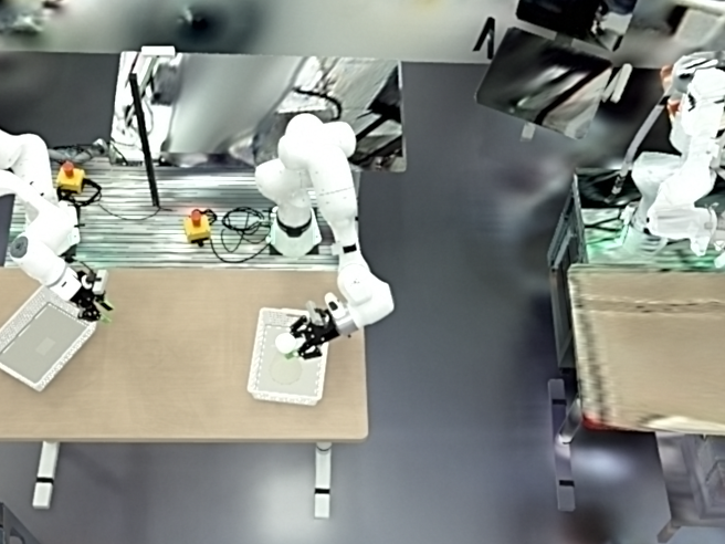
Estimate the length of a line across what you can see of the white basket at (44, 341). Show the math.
Real size ≈ 21.4 cm
Edge pixels: (14, 315), (67, 362)
Size in pixels = √((67 − 14)² + (362 − 315)²) = 71 px
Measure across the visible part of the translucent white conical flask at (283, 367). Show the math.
Real size ≈ 9.8 cm
Edge pixels: (272, 362), (300, 376)
Size in pixels = √((300 − 272)² + (376 − 362)²) = 31 px
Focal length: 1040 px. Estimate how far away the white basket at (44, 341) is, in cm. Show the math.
Distance from the camera = focal length × real size ÷ size in pixels = 1040 × 21.4 ÷ 71 = 313.5 cm
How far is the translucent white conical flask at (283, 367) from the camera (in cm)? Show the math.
Distance from the camera = focal length × real size ÷ size in pixels = 1040 × 9.8 ÷ 31 = 328.8 cm
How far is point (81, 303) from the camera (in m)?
2.943
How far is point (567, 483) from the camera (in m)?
3.787
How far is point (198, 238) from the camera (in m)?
3.531
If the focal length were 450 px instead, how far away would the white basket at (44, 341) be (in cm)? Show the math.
Distance from the camera = focal length × real size ÷ size in pixels = 450 × 21.4 ÷ 71 = 135.6 cm
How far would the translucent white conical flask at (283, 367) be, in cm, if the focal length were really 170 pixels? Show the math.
Distance from the camera = focal length × real size ÷ size in pixels = 170 × 9.8 ÷ 31 = 53.7 cm
